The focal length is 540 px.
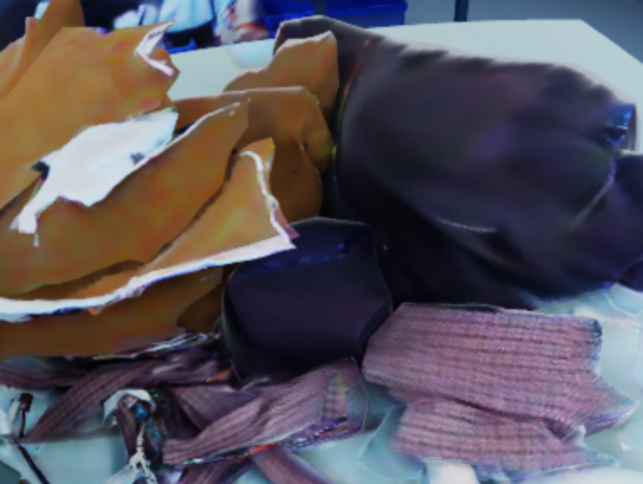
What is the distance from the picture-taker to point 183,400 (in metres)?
0.589

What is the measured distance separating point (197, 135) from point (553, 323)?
53.0 centimetres

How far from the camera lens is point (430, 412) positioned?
57.1 cm

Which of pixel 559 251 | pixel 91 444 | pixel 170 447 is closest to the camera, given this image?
pixel 170 447

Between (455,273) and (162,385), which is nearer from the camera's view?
(162,385)

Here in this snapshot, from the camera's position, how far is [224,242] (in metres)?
0.581

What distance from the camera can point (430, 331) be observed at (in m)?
0.659

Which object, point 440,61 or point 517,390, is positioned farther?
point 440,61

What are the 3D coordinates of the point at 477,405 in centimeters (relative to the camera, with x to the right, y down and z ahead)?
(17.3, 18.2, 55.8)

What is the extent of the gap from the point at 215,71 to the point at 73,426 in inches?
38.09

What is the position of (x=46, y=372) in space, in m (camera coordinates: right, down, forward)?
(-0.392, 0.188, 0.680)

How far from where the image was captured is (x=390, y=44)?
0.828 metres

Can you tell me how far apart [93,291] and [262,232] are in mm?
210

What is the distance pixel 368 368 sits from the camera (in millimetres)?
613

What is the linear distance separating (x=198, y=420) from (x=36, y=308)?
0.226 meters

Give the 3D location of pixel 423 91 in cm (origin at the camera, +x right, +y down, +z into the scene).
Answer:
(13.5, -19.8, 67.9)

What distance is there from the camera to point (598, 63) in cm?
132.6

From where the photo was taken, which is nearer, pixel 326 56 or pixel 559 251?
pixel 559 251

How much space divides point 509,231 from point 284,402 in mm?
338

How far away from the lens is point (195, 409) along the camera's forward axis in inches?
22.81

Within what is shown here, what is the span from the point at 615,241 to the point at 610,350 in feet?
0.508

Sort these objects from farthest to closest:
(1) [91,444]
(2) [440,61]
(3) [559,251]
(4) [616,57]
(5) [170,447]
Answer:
1. (4) [616,57]
2. (2) [440,61]
3. (3) [559,251]
4. (1) [91,444]
5. (5) [170,447]

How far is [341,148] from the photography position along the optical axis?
0.736 meters
